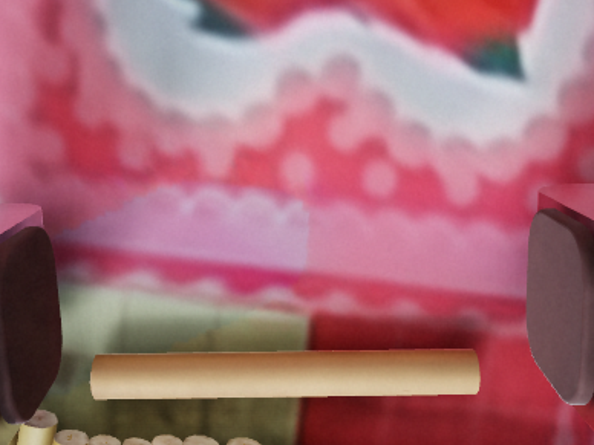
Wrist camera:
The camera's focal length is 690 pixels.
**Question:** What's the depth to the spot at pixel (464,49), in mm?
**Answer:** approximately 143 mm

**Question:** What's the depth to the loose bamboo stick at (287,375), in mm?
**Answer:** approximately 146 mm

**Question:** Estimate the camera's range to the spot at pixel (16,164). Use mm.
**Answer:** approximately 146 mm

